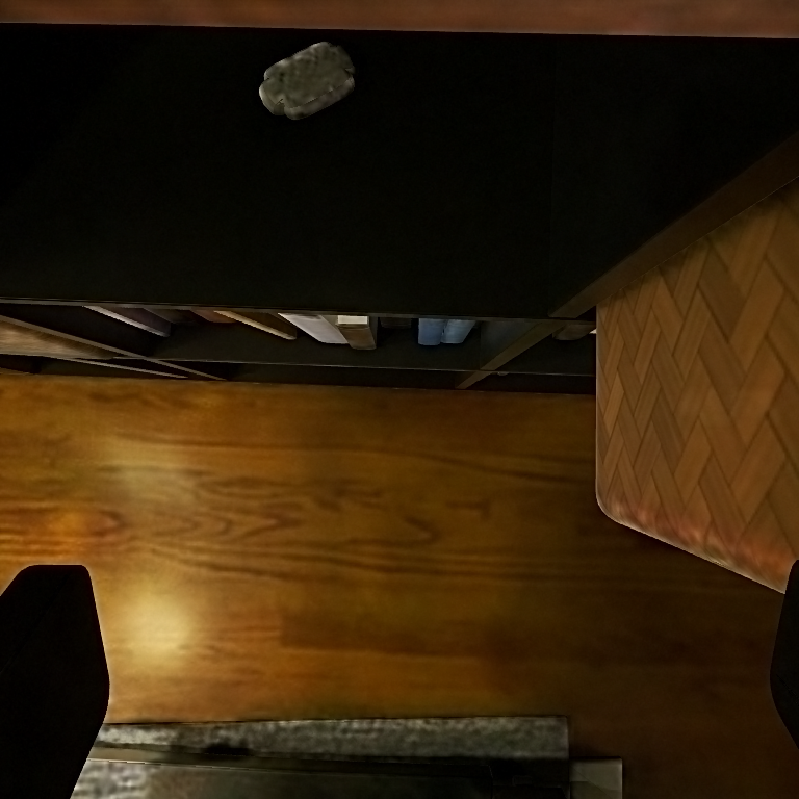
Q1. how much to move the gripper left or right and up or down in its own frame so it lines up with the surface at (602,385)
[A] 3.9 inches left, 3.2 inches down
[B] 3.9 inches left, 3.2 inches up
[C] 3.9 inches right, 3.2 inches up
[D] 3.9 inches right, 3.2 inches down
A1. D

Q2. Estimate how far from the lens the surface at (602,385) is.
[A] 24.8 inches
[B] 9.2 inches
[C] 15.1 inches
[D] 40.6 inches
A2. C

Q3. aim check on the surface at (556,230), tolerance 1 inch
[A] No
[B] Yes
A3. A

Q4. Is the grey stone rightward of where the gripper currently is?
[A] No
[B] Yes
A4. A

